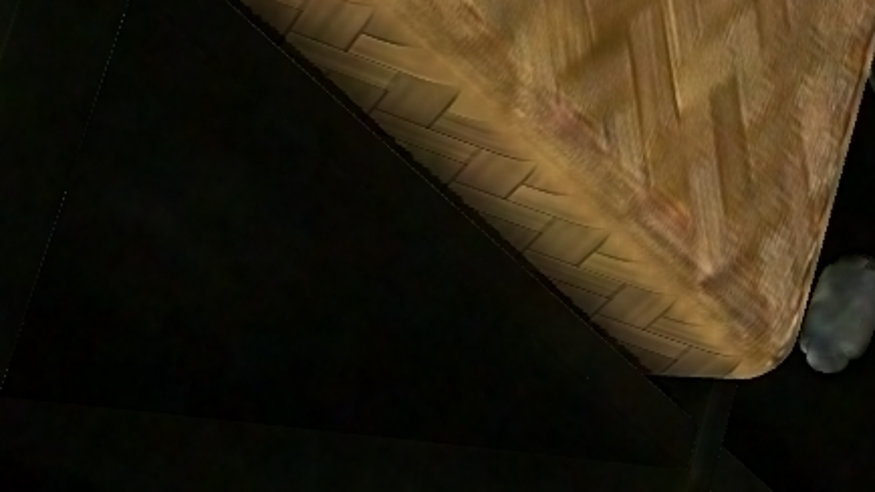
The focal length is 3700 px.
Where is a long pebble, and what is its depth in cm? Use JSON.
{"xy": [837, 307], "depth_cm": 157.9}
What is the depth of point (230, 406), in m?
1.243
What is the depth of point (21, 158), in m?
0.869
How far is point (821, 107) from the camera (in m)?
1.174
